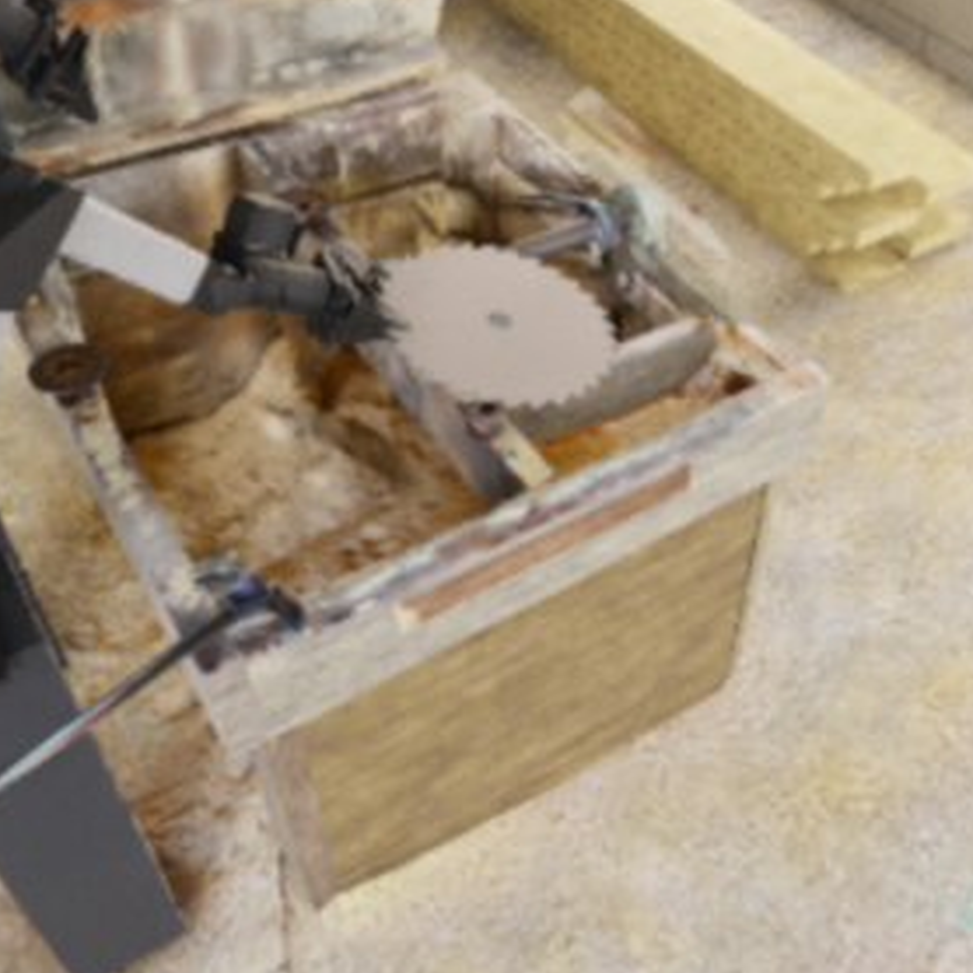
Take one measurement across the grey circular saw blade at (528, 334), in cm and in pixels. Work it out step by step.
Actual size: about 29.9 cm
Edge pixels: (378, 294), (615, 357)
Size in pixels = sqrt((615 - 378)^2 + (357 - 294)^2) = 245 px
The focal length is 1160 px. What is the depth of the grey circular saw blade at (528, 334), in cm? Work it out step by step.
Depth = focal length * actual size / size in pixels = 1160 * 29.9 / 245 = 141.6 cm
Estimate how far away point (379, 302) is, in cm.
135.9
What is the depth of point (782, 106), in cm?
268.2
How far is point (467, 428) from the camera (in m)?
1.329
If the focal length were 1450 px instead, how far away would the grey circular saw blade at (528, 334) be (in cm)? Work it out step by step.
Depth = focal length * actual size / size in pixels = 1450 * 29.9 / 245 = 177.0 cm
